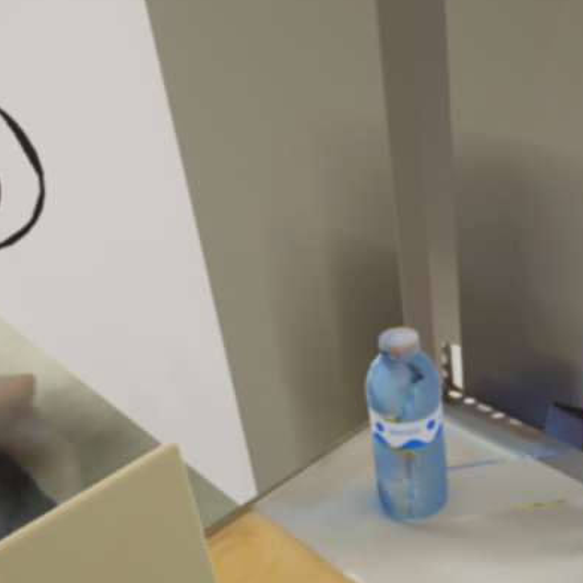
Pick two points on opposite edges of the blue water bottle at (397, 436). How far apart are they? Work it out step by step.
True size ≈ 5.5 cm
Edges: (372, 439), (442, 431)
Apparent size = √((442 − 372)² + (439 − 431)²) = 70 px
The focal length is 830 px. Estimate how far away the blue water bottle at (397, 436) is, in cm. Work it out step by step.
Depth = focal length × true size ÷ apparent size = 830 × 5.5 ÷ 70 = 65.2 cm
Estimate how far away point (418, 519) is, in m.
0.69
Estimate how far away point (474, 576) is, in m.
0.63
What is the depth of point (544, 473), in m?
0.71
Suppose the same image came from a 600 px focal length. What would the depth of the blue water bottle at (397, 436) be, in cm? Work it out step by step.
Depth = focal length × true size ÷ apparent size = 600 × 5.5 ÷ 70 = 47.1 cm
